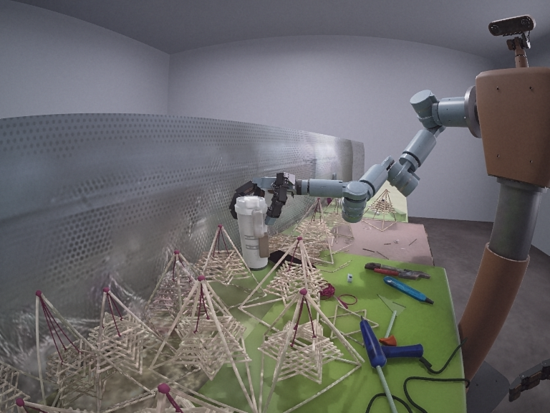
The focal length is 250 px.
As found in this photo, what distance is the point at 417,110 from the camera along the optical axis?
2.468 feet

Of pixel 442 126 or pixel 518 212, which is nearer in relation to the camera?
pixel 518 212

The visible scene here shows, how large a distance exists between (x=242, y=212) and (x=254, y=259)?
12.9cm

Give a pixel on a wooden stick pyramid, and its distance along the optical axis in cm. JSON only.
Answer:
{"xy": [132, 326], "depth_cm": 31.5}

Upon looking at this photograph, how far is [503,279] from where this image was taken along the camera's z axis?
46.1 cm

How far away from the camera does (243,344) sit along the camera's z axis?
409 millimetres

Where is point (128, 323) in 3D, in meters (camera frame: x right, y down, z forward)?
(-0.223, 0.177, 0.309)

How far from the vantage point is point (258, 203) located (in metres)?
0.598

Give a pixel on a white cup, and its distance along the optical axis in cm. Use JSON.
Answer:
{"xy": [258, 242], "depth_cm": 62.2}

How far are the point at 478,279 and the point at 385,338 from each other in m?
0.429

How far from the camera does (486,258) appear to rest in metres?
0.525

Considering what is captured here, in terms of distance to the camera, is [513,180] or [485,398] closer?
[513,180]

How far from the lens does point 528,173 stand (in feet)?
1.230

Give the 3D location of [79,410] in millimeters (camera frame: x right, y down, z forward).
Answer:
(-220, 229, 152)

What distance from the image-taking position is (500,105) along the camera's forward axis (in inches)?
16.49

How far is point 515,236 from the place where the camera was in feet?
1.439

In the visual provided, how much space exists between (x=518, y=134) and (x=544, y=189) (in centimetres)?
16.3

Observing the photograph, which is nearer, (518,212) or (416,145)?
(518,212)

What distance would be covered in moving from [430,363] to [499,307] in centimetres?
40.0
